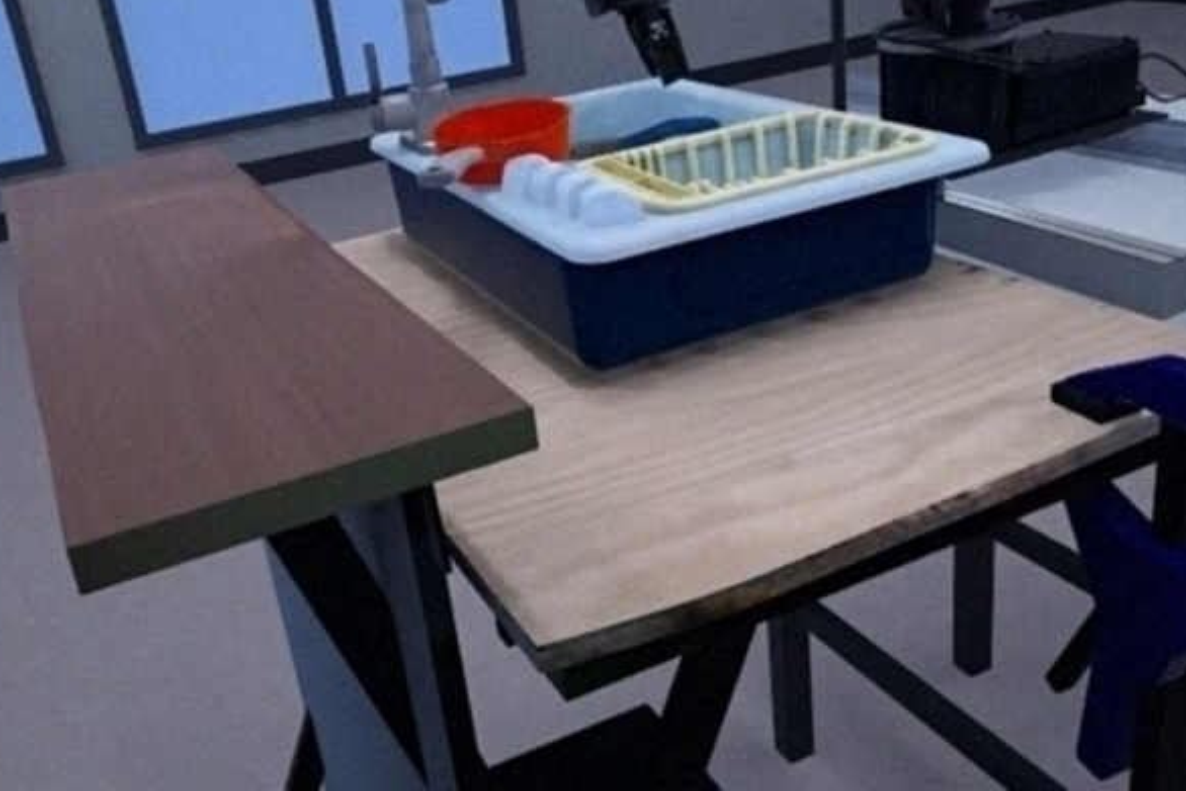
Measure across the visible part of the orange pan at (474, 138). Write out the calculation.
Real size ≈ 8.5 cm
Edge pixels: (435, 146), (570, 137)
Size in the image = √((570 − 435)² + (146 − 137)²) = 135 px
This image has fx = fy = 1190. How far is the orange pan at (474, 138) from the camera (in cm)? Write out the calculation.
Depth = focal length × real size ÷ size in the image = 1190 × 8.5 ÷ 135 = 74.9 cm
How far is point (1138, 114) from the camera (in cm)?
90.5
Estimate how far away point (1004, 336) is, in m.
0.64
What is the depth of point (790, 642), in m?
1.34
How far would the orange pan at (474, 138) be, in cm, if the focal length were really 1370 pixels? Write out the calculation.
Depth = focal length × real size ÷ size in the image = 1370 × 8.5 ÷ 135 = 86.3 cm
